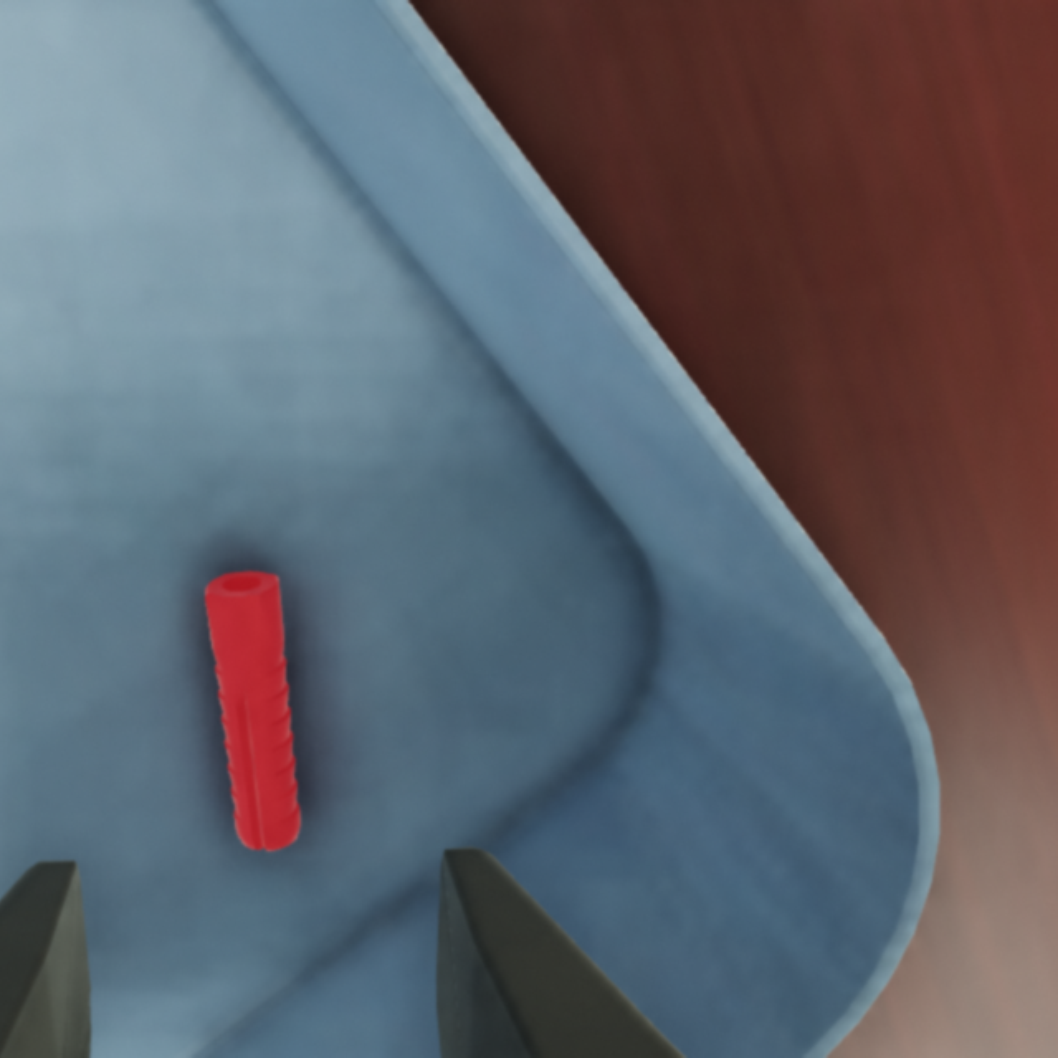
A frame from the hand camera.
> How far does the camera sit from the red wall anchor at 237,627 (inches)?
It's about 5 in away.
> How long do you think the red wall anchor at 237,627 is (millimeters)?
Somewhere around 25 mm.
